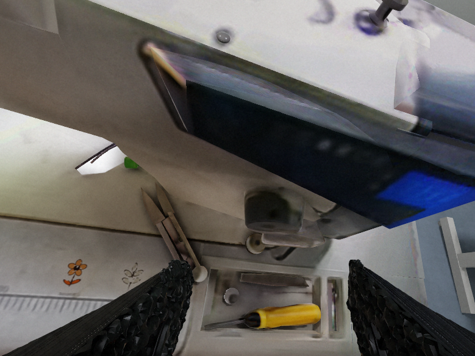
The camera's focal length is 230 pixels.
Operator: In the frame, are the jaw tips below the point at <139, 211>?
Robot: Yes.
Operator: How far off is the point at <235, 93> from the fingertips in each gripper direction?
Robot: 1.6cm to the left, then 6.8cm up, then 4.1cm forward.
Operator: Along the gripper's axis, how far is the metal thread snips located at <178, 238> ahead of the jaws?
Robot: 13.6cm.
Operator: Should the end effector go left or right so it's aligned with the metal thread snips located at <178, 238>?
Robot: Left.
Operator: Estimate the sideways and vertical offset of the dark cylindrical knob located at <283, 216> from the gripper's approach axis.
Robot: 0.9cm to the right, then 2.0cm down.
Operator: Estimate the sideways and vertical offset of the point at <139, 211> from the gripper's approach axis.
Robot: 14.7cm to the left, then 5.7cm down.
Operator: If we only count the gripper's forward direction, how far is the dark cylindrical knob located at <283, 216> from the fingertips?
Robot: 8.0cm.
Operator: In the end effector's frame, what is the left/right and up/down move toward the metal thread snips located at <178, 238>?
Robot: 10.1cm to the left, then 8.1cm down.
